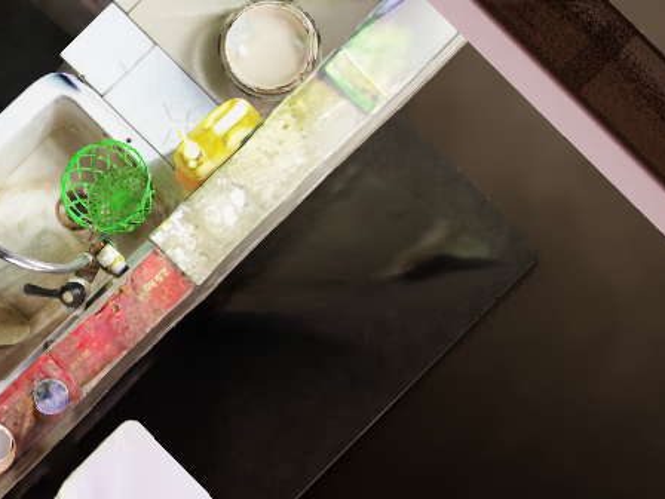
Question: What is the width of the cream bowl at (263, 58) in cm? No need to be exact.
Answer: 14

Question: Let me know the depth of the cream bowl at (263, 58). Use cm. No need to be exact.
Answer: 491

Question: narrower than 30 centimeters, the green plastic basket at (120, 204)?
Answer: Yep

